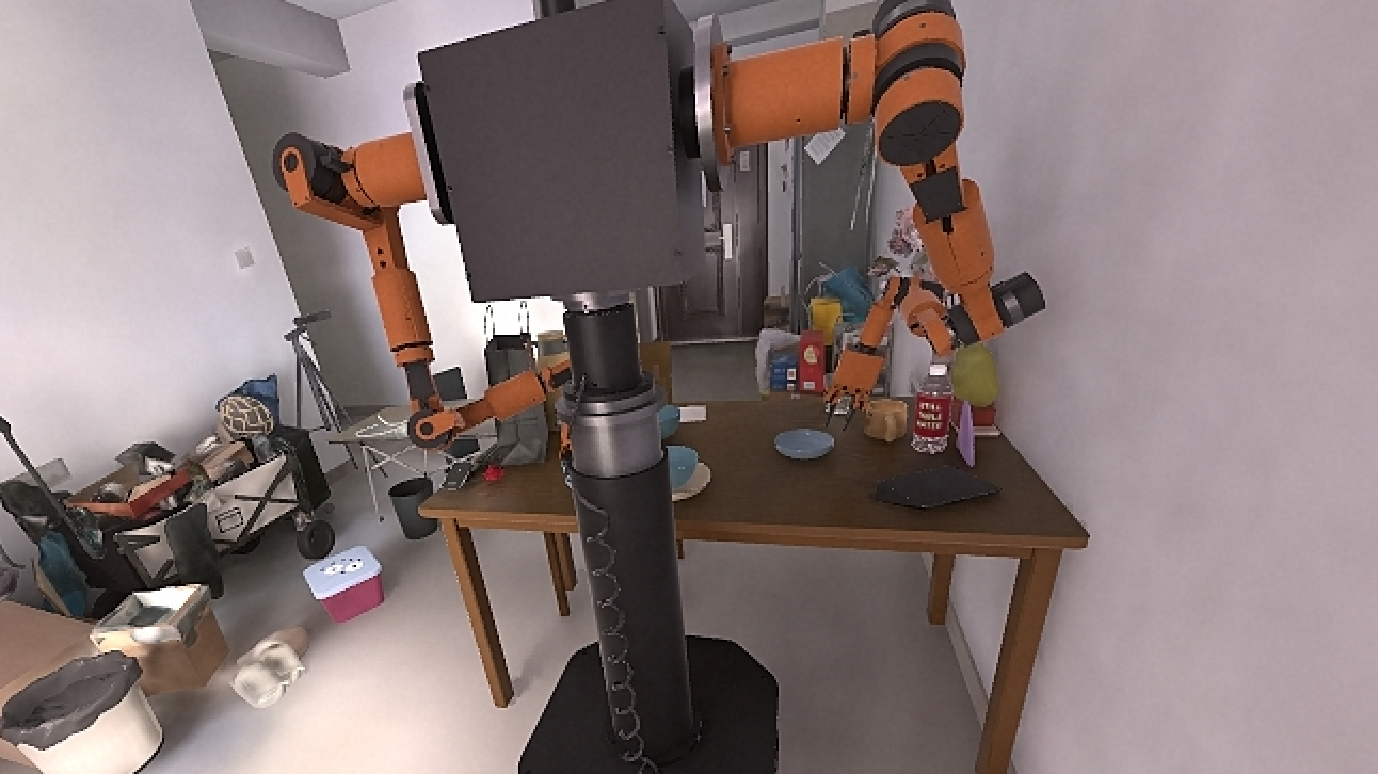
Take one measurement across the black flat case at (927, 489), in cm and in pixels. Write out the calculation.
Physical size ≈ 21.4 cm
Opposite edges: (879, 501), (981, 478)
Apparent size = √((981 - 879)² + (501 - 478)²) = 105 px
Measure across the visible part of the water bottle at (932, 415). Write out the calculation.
Physical size ≈ 17.4 cm
Opposite edges: (928, 451), (937, 375)
Apparent size = √((937 - 928)² + (451 - 375)²) = 77 px
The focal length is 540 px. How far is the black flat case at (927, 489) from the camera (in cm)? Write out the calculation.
Distance = focal length · physical size / apparent size = 540 · 21.4 / 105 = 110.1 cm
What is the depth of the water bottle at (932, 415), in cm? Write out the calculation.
Distance = focal length · physical size / apparent size = 540 · 17.4 / 77 = 122.0 cm
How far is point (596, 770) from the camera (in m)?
1.002
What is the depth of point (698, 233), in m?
0.705
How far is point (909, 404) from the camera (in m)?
1.539
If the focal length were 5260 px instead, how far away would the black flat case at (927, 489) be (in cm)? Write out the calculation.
Distance = focal length · physical size / apparent size = 5260 · 21.4 / 105 = 1072.0 cm
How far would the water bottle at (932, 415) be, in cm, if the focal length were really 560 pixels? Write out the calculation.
Distance = focal length · physical size / apparent size = 560 · 17.4 / 77 = 126.5 cm
